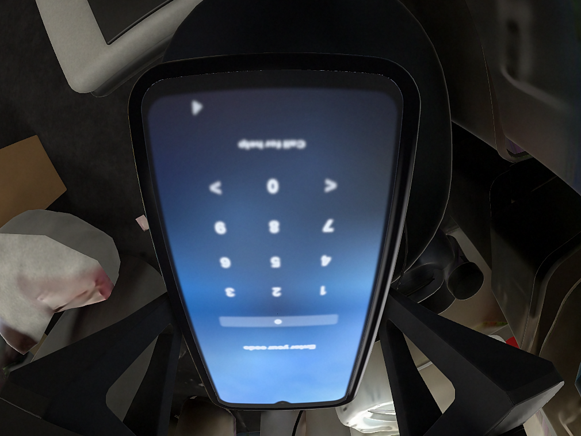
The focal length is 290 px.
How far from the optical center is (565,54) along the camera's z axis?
0.105 meters

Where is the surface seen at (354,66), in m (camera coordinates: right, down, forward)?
(0.016, -0.038, 0.065)

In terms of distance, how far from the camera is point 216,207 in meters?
0.082

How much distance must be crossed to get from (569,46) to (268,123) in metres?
0.201

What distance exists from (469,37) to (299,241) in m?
0.321

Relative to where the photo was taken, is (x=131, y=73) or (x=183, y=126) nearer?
(x=183, y=126)

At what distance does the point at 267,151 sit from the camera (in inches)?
2.95

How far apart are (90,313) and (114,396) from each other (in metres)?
0.220

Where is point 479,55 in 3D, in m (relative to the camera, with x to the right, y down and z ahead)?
(0.205, -0.177, 0.233)

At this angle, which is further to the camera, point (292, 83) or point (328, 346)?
point (328, 346)

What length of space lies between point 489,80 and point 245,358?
0.332 m

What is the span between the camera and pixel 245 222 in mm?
85

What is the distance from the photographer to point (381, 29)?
251mm

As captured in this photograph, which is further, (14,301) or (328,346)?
(14,301)

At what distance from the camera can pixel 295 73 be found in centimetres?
6.6

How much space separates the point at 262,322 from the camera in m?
0.104

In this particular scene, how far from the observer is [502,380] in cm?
4.1

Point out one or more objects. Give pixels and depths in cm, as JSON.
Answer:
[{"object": "white sack", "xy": [30, 287], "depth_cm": 43.9}, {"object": "black smartphone", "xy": [241, 148], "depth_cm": 7.4}]
